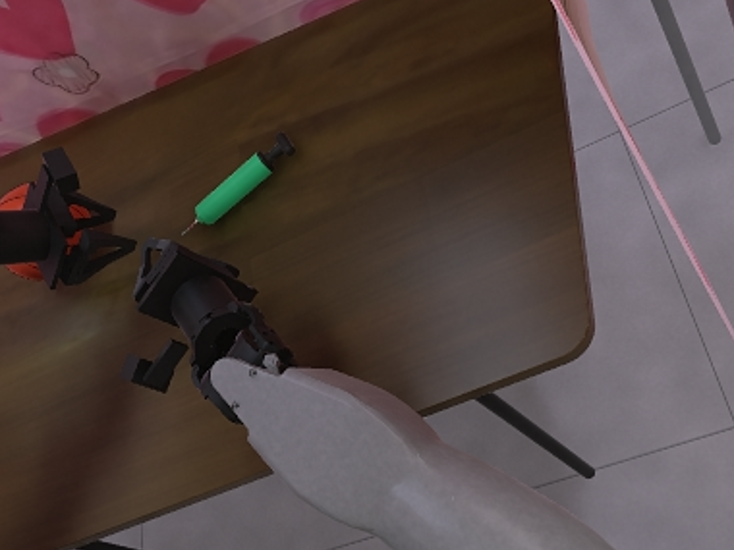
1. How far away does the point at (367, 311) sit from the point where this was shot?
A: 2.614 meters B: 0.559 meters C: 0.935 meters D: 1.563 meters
C: 0.935 meters
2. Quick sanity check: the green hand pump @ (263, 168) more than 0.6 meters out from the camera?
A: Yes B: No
A: Yes
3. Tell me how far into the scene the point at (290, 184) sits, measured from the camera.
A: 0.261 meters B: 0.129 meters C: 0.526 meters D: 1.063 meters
D: 1.063 meters
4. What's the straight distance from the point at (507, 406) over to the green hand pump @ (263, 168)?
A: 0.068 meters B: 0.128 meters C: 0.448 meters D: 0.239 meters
C: 0.448 meters
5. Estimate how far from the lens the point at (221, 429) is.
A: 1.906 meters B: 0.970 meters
B: 0.970 meters
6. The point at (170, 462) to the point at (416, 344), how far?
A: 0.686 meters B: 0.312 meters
B: 0.312 meters
